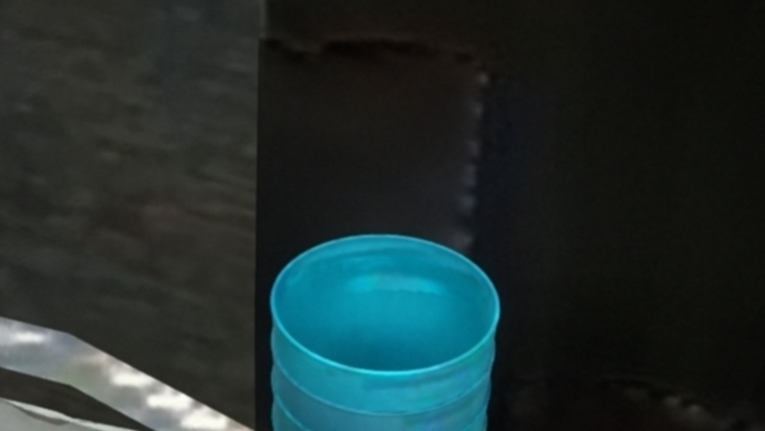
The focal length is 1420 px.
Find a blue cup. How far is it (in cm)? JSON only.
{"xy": [376, 318], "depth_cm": 53.1}
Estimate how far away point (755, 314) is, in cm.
82.2
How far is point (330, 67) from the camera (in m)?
0.818
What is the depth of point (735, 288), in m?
0.816
